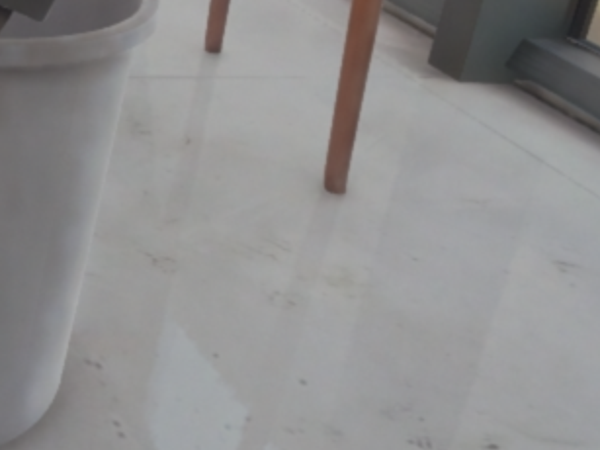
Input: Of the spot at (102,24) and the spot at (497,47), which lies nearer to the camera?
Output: the spot at (102,24)
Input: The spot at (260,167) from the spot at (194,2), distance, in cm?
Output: ~50.1 cm
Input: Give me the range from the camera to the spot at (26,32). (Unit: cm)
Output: ~67.6 cm
